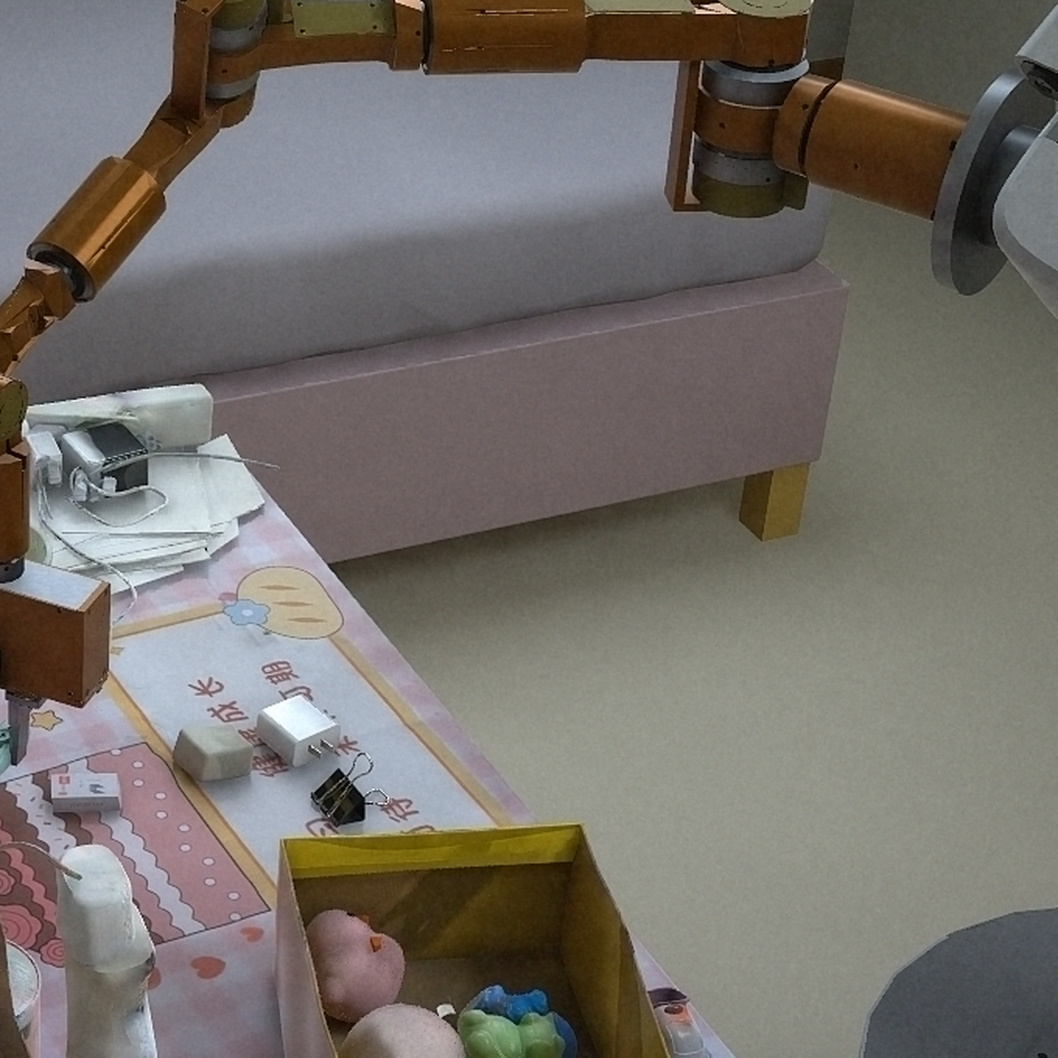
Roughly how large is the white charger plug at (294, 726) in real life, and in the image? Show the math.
Physical size ~ 5.7 cm
Endpoints: (270, 706), (326, 754)
Size in the image = sqrt((326 - 270)**2 + (754 - 706)**2) = 74 px
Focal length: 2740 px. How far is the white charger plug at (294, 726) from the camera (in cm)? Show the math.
Depth = focal length * physical size / size in the image = 2740 * 5.7 / 74 = 211.1 cm
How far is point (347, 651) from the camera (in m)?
2.23
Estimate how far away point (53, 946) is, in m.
1.90
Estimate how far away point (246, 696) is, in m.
2.17
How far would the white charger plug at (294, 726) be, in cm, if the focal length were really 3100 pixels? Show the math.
Depth = focal length * physical size / size in the image = 3100 * 5.7 / 74 = 238.8 cm
